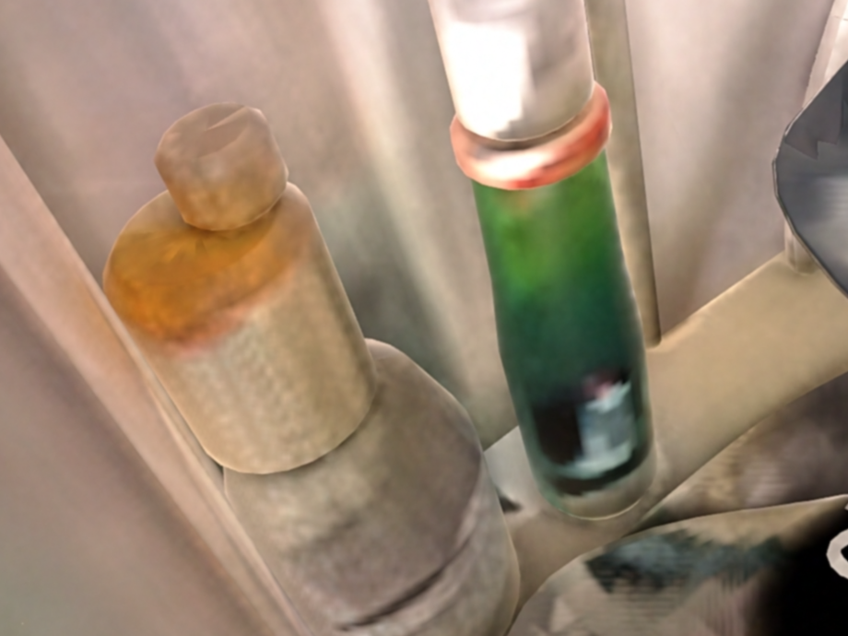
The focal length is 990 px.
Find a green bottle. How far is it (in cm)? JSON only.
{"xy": [535, 218], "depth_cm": 26.1}
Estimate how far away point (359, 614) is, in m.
0.288
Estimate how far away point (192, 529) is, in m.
0.121
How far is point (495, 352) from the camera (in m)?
0.458
